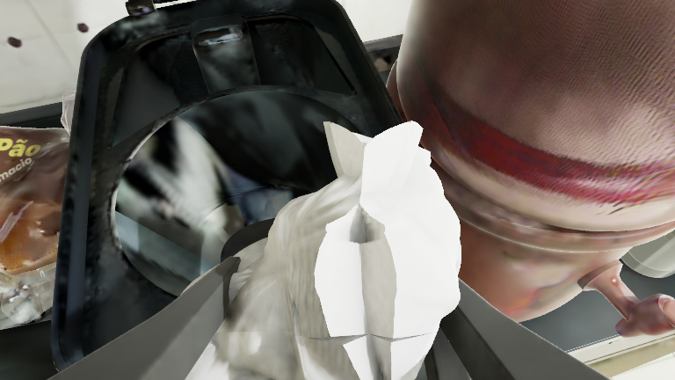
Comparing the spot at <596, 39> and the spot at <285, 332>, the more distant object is the spot at <596, 39>.
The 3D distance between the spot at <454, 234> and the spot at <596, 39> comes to 4.2 inches.
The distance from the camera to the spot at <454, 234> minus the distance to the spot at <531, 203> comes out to -5.0 inches.
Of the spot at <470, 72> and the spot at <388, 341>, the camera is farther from the spot at <470, 72>.
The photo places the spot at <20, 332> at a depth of 15.4 inches.
